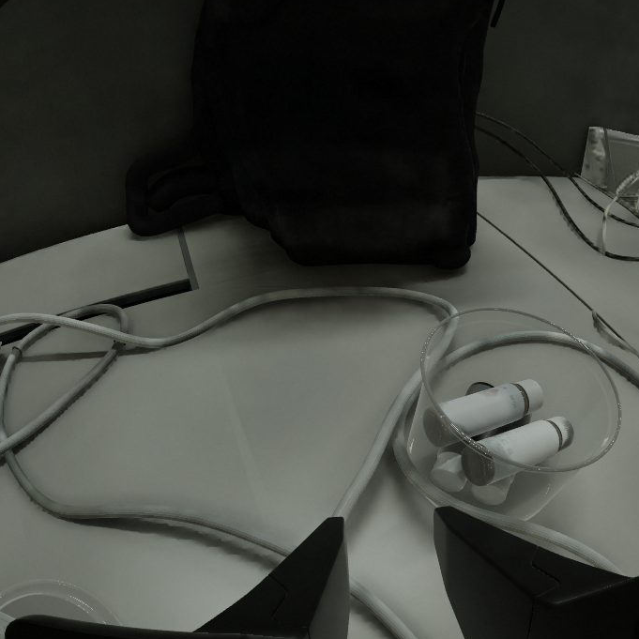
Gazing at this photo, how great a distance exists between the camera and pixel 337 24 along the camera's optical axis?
0.922 ft

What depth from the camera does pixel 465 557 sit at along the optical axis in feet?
0.24

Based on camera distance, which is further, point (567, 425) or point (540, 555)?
point (567, 425)

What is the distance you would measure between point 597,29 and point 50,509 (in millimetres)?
912

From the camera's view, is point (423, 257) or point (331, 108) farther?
point (423, 257)

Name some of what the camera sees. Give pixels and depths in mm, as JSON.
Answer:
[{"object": "black backpack", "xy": [380, 41], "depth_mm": 293}]

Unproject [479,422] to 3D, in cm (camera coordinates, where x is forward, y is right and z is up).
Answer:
(23.1, 8.9, -5.6)

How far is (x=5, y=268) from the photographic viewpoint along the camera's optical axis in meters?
0.43

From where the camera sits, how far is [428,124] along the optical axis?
0.33 meters

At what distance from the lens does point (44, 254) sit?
0.45m

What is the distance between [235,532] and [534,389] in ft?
0.63

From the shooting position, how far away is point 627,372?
1.042 ft

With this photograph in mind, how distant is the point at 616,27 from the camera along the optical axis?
0.54 meters

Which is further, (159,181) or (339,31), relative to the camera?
(159,181)

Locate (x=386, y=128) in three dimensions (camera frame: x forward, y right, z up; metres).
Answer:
(0.332, 0.050, 0.154)

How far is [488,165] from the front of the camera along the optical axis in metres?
0.66

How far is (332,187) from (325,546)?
33.2 cm

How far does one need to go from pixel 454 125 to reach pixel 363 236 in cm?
13.0
